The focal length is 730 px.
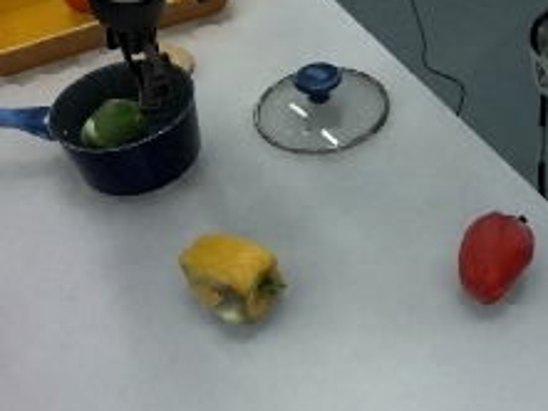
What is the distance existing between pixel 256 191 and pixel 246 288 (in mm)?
199

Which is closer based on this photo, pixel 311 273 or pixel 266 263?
pixel 266 263

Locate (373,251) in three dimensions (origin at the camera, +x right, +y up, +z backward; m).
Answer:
(0.101, -0.047, -0.740)

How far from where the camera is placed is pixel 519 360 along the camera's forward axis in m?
0.628

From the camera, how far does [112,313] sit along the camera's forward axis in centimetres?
73.3

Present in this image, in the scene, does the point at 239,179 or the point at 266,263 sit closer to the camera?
the point at 266,263

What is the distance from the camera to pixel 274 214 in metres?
0.799

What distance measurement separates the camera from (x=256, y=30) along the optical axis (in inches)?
42.30

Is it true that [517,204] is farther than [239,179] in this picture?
No

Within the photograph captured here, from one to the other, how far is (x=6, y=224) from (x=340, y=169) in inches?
15.61

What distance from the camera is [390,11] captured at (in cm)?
246.9

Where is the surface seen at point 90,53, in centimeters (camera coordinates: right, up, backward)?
(-27.7, 23.0, -109.9)

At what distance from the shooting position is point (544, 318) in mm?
655

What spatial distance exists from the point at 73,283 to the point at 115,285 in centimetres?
4.8

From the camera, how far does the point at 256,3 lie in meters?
1.131

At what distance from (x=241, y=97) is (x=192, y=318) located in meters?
0.357

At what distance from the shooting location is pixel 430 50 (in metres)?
2.272
